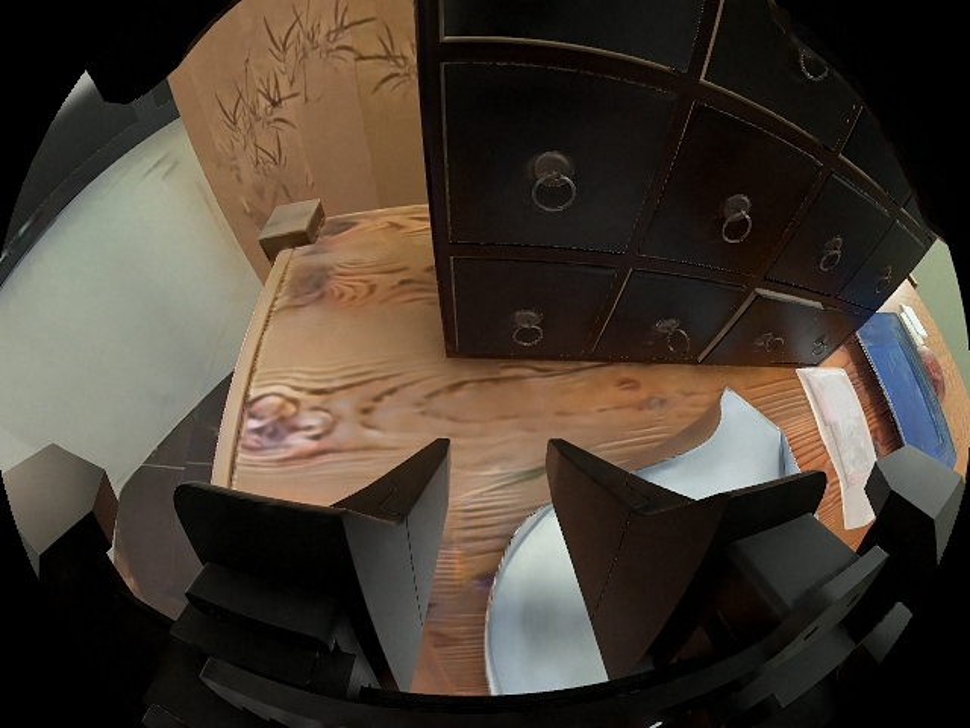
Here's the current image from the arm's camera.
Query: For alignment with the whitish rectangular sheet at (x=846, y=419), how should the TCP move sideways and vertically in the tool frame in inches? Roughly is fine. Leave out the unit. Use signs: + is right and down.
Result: [15, 2]
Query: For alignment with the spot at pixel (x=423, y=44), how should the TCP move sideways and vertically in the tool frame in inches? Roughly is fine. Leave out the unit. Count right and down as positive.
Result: [-1, -6]
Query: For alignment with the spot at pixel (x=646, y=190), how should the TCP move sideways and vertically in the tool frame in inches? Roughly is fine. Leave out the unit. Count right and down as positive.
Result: [3, -4]
